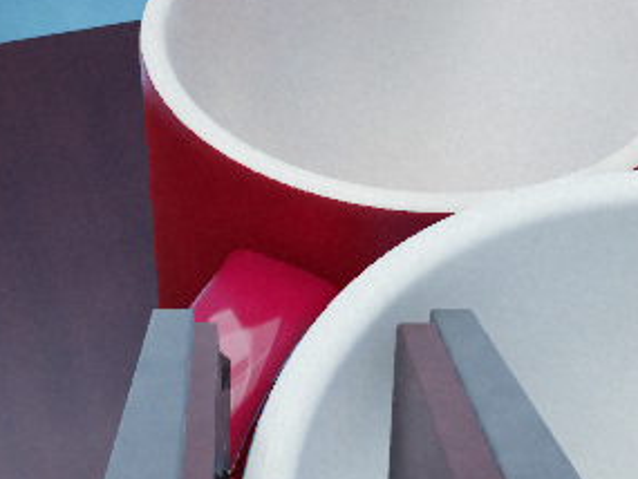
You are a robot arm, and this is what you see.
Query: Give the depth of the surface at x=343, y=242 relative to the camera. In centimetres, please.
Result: I'd estimate 14.8 centimetres.
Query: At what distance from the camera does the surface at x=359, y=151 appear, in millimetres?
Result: Maybe 233 millimetres.
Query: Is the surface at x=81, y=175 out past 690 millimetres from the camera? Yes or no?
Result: no
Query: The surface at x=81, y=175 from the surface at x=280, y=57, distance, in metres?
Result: It comes to 0.169 metres.
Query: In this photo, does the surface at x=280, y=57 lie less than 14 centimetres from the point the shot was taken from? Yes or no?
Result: no
